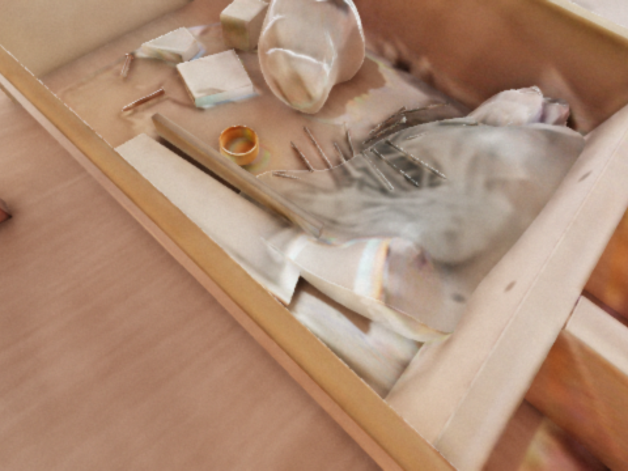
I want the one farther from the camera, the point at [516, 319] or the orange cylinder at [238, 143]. orange cylinder at [238, 143]
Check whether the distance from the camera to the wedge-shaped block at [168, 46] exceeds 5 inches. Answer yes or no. Yes.
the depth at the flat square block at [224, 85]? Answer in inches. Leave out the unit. 9.9
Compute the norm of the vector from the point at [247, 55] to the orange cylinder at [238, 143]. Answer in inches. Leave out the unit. 4.0
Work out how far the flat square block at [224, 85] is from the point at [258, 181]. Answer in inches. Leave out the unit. 4.1
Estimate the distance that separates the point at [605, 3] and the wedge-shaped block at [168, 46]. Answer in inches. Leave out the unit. 19.3
